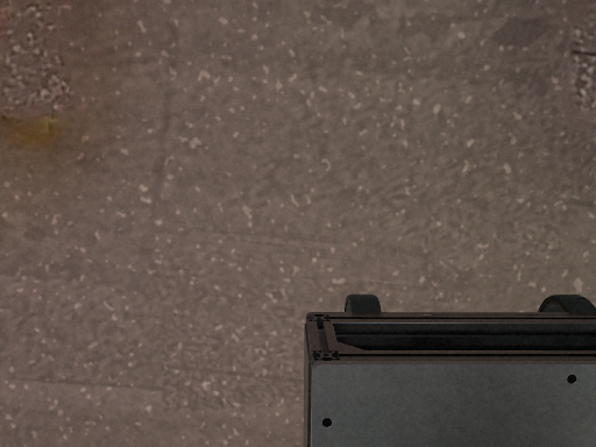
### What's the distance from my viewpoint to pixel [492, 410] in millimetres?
About 583 mm.

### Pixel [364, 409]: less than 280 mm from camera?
no

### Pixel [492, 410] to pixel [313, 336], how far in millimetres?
Around 198 mm, point to point.

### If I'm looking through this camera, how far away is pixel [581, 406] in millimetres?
Maybe 584 mm.

